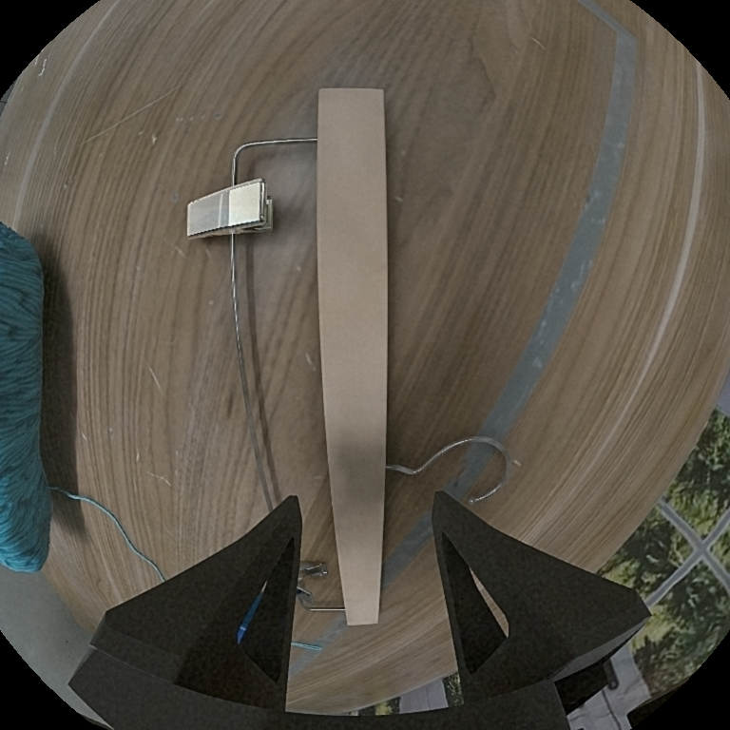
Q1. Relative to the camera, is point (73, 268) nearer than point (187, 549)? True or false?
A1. true

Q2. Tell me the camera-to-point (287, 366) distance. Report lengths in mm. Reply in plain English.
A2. Close to 142 millimetres.

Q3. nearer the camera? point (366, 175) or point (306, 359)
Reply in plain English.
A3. Point (366, 175) is closer to the camera.

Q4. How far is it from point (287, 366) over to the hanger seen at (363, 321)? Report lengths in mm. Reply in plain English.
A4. Straight line: 45 millimetres.

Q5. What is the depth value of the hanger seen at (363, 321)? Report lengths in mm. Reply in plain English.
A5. It's about 122 millimetres away.

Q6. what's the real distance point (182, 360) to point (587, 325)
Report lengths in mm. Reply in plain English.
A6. roughly 216 millimetres

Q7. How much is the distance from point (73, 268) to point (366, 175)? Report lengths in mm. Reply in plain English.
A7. The distance is about 172 millimetres.

